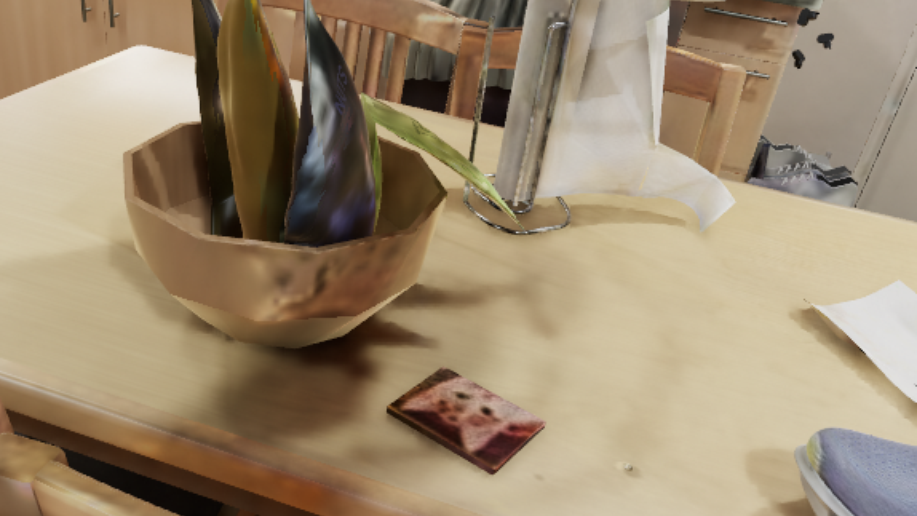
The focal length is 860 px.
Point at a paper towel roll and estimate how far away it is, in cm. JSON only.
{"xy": [601, 93], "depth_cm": 91.4}
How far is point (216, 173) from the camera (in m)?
0.747
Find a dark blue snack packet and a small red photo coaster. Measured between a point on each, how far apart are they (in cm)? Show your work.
Dark blue snack packet: pixel (339, 142), depth ~ 55.0 cm
Small red photo coaster: pixel (446, 408), depth ~ 64.7 cm
Difference in the image plane ~ 19.4 cm
Depth difference = 64.7 - 55.0 = 9.7 cm
Distance = sqrt(difference in the image plane**2 + depth difference**2) = sqrt(19.4**2 + 9.7**2) = 21.7 cm
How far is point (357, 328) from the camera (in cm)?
73.4
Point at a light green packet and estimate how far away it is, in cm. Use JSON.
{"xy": [411, 127], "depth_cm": 68.1}
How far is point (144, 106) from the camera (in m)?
1.103
